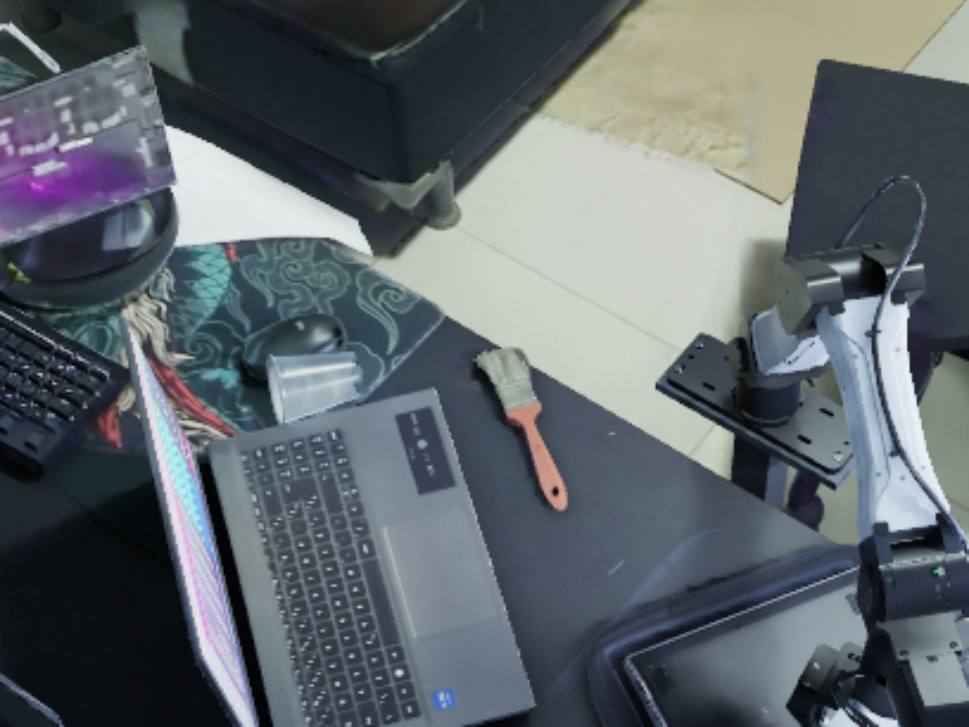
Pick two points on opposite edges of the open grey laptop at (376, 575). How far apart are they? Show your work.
Real size ≈ 22.7 cm
Edge pixels: (247, 608), (486, 548)
Size in pixels = √((486 − 247)² + (608 − 548)²) = 246 px
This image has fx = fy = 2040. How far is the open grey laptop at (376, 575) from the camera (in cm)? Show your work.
Distance = focal length × real size / size in pixels = 2040 × 22.7 / 246 = 188.2 cm
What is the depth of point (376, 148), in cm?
298.2
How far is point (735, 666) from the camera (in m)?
1.806
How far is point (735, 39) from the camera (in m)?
3.424
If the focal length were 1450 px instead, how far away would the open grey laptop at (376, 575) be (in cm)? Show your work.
Distance = focal length × real size / size in pixels = 1450 × 22.7 / 246 = 133.8 cm
